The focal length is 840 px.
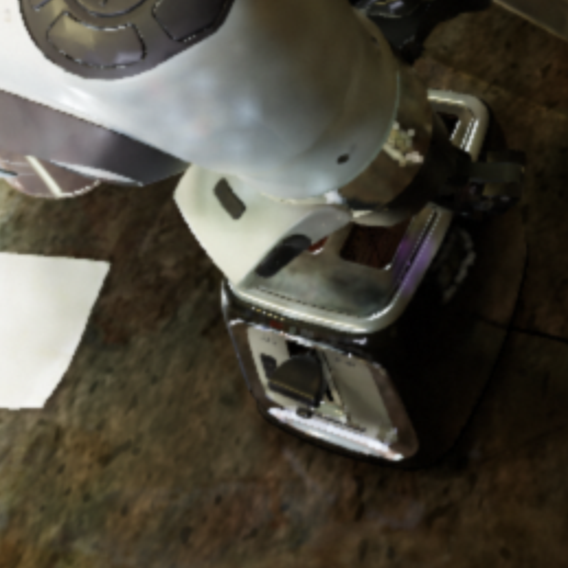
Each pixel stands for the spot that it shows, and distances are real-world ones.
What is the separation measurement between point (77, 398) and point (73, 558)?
0.459ft

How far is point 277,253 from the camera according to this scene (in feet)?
1.275

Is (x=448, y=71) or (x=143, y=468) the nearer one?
(x=143, y=468)

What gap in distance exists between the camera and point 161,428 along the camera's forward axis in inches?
27.92

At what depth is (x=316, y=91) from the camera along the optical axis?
0.286 m

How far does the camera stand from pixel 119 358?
0.755 m

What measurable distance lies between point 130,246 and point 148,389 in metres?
0.161

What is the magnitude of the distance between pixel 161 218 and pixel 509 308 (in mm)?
361

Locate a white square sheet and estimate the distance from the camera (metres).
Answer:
[3, 308], 0.808 metres

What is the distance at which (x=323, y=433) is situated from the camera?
63.6cm

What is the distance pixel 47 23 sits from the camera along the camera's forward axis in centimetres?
25.5

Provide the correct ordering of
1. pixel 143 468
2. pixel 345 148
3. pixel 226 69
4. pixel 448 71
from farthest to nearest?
pixel 448 71, pixel 143 468, pixel 345 148, pixel 226 69

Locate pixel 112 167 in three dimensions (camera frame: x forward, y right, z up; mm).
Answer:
(325, -66, 45)

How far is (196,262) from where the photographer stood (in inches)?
31.44

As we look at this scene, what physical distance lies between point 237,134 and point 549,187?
55.8cm

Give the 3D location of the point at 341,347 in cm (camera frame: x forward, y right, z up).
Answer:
(51.7, 3.5, -3.9)

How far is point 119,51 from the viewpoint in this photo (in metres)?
0.246
